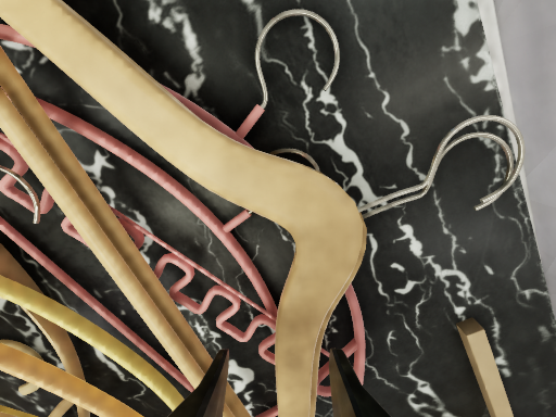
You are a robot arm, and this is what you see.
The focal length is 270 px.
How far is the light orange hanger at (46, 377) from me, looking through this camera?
about 6.4 inches
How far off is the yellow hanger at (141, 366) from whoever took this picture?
about 7.6 inches
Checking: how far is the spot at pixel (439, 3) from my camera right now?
about 5.8 inches
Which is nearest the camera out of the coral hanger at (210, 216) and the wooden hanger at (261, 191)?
the wooden hanger
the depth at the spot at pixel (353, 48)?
about 6.1 inches
